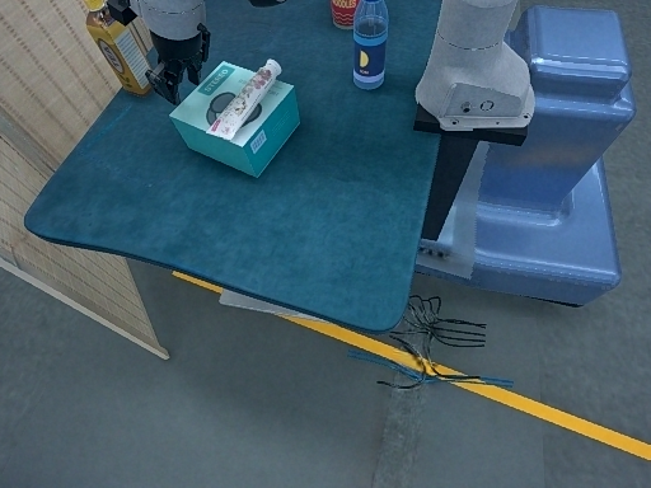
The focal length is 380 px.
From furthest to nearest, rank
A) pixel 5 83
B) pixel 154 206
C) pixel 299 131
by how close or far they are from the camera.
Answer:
pixel 5 83 → pixel 299 131 → pixel 154 206

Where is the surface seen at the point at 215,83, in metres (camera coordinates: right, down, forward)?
(-0.205, -0.300, 0.715)

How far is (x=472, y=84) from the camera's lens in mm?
658

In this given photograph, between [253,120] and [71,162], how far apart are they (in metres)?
0.398

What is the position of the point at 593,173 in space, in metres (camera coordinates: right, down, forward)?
(0.843, -0.222, 1.207)

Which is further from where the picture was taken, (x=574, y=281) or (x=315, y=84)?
(x=574, y=281)

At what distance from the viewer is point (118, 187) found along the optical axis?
2.391 ft

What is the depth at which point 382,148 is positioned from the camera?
2.417 feet

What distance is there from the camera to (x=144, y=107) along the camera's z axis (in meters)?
0.827

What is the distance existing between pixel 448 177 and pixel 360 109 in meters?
0.255

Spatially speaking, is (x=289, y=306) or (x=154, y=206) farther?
(x=154, y=206)

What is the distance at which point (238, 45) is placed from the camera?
908mm

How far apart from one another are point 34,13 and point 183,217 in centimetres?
75.2

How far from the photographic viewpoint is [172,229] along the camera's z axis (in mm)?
678

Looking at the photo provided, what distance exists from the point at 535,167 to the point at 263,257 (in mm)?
767

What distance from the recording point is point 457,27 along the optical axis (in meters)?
0.596

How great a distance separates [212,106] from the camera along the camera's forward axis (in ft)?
2.255

